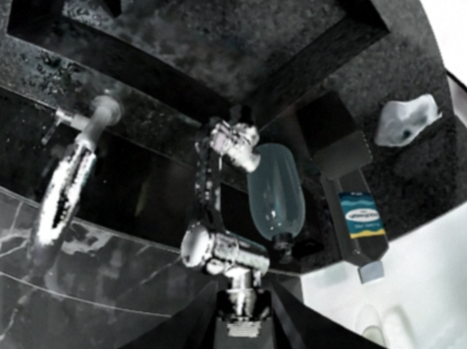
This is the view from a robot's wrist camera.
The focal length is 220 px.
> What is the lateral distance, with direction, from the gripper tips to the soap dispenser bottle located at 276,189?
right by 4.6 centimeters
> On which side, left or right, of the fingers is the faucet located at 107,113?
left
> What distance along the pointing axis separates the jaws from the mouthwash bottle located at 346,189?
approx. 24.8 centimeters
> What vertical jog, in the tool frame, puts the fingertips in line with the faucet located at 107,113?
up by 10.5 centimeters
> Is the gripper to the left of the mouthwash bottle located at 346,189 in the image?
yes
> how far ahead of the gripper tips is the faucet located at 107,113 along its axis
approx. 18.5 centimeters
> Tell me the along-axis distance from the gripper's tips to the soap dispenser bottle located at 276,189.
approx. 18.4 centimeters
